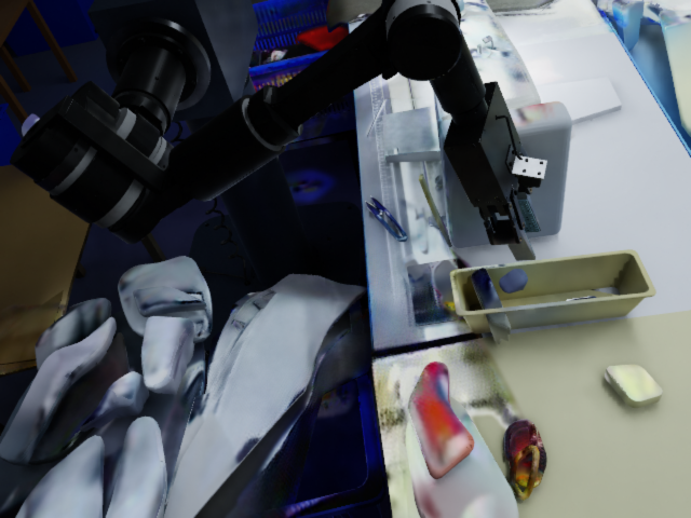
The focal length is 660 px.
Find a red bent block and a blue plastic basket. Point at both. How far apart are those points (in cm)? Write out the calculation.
Red bent block: at (430, 414), depth ≈ 80.0 cm
Blue plastic basket: at (282, 8), depth ≈ 211.4 cm
Offset across the image ≈ 104.3 cm
Depth offset = 211.4 − 80.0 = 131.4 cm
Total distance = √(offset across the image² + depth offset²) = √(104.3² + 131.4²) = 167.8 cm
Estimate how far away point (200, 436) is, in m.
1.018
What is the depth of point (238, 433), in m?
1.010
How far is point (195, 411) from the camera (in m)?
1.062
